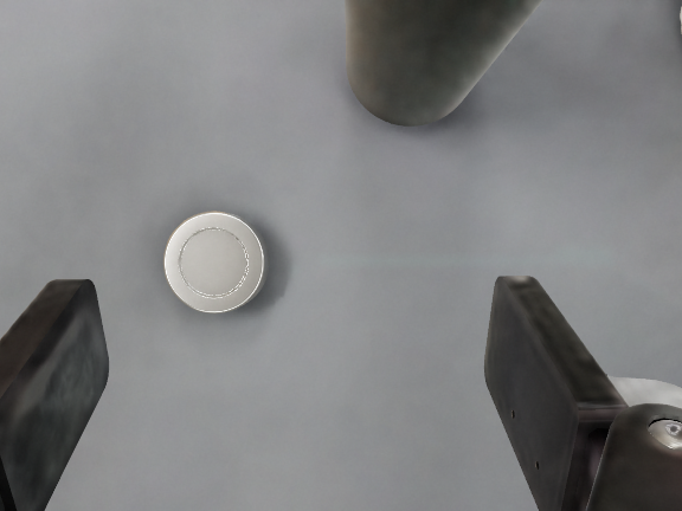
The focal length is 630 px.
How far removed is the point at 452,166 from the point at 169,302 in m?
0.180

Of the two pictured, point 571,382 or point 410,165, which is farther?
point 410,165

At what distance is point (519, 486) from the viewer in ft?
1.196

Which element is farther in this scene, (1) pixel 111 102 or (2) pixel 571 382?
(1) pixel 111 102

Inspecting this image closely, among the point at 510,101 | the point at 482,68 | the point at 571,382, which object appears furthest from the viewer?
the point at 510,101

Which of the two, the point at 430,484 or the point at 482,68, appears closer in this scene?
the point at 482,68

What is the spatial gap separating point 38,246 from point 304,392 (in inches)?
7.00

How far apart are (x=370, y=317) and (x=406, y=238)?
5.0cm

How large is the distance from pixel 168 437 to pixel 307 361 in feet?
0.305

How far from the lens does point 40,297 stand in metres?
0.098

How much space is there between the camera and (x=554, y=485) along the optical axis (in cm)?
8.4

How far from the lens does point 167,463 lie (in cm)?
36.7

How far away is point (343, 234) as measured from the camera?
362mm

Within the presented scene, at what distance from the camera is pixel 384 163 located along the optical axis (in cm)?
36.0

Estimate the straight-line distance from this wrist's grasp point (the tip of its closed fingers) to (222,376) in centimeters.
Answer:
26.0

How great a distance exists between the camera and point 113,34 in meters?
0.361

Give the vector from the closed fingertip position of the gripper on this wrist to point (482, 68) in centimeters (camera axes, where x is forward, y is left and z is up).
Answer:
(13.8, -6.5, 8.4)

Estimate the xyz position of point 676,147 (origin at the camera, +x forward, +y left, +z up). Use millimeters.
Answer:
(358, -185, 60)

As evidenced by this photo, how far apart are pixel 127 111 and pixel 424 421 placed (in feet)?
0.812

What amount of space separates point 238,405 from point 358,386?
0.230ft

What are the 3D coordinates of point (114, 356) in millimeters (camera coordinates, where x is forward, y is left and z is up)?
(365, 133, -59)

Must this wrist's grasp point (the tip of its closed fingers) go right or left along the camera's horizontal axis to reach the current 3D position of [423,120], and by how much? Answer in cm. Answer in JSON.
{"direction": "right", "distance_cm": 5.2}

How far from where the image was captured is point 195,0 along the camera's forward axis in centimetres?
36.0

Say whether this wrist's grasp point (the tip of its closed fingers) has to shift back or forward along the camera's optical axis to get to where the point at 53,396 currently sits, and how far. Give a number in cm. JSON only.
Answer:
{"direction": "back", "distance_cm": 2.8}

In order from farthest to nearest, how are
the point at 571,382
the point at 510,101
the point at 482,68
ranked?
the point at 510,101, the point at 482,68, the point at 571,382

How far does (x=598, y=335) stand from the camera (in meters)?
0.362

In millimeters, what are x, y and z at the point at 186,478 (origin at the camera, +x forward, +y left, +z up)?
(367, 90, -131)
